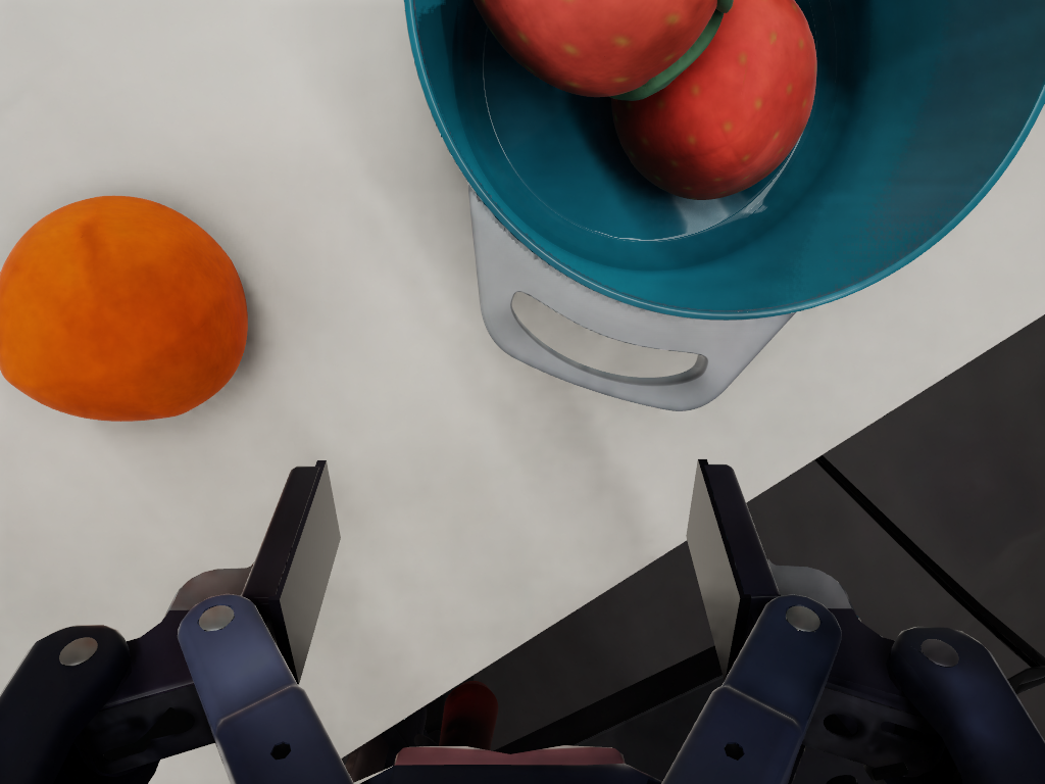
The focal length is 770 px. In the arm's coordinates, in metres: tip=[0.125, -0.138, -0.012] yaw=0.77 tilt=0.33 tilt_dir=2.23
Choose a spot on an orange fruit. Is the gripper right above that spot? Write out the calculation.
Orange fruit: pixel (105, 321)
Going straight down, the gripper lands at: (509, 410)
Offset right in the image ≈ -0.090 m
Offset up in the image ≈ 0.034 m
Image right, in the arm's axes = (cos(yaw), sin(yaw)) = (cos(0.77), sin(0.77)) = (0.718, 0.696)
Image up, in the arm's axes = (-sin(yaw), cos(yaw)) = (-0.696, 0.718)
Move = offset right × image right + offset up × image up = -0.090 × (0.718, 0.696) + 0.034 × (-0.696, 0.718) = (-0.088, -0.038) m
Goal = tip + move = (0.125, -0.138) + (-0.088, -0.038) = (0.037, -0.176) m
Distance to move = √((-0.088)² + (-0.038)²) = 0.096 m
Lined up (within 0.02 m)? 0.096 ≥ 0.02, so no
